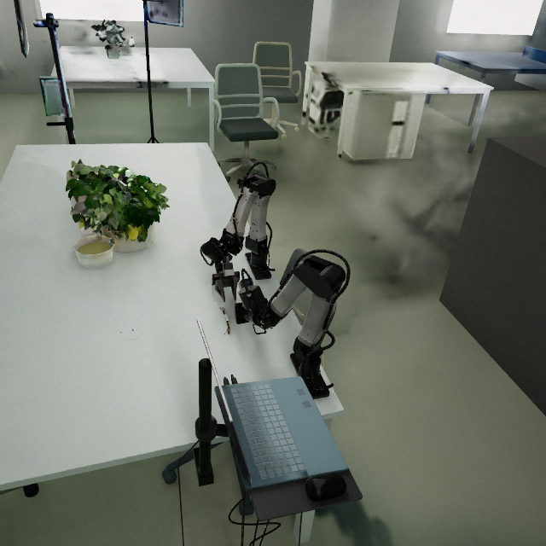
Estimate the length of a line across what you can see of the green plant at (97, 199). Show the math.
Real size ≈ 38.0 cm
Endpoints: (66, 186), (154, 224)
Apparent size = √((154 − 66)² + (224 − 186)²) = 96 px
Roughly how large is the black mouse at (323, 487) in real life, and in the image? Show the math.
Real size ≈ 9.4 cm
Endpoints: (305, 491), (346, 483)
Apparent size = √((346 − 305)² + (491 − 483)²) = 42 px
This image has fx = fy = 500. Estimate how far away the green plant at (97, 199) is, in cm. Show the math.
Distance = focal length × real size ÷ apparent size = 500 × 38.0 ÷ 96 = 197.9 cm
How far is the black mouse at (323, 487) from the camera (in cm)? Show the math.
Distance = focal length × real size ÷ apparent size = 500 × 9.4 ÷ 42 = 111.9 cm
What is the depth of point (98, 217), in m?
1.957
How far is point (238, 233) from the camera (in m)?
1.871
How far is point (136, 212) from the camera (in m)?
2.007
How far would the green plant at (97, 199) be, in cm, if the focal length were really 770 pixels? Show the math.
Distance = focal length × real size ÷ apparent size = 770 × 38.0 ÷ 96 = 304.8 cm
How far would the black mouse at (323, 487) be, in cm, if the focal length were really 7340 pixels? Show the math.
Distance = focal length × real size ÷ apparent size = 7340 × 9.4 ÷ 42 = 1642.8 cm
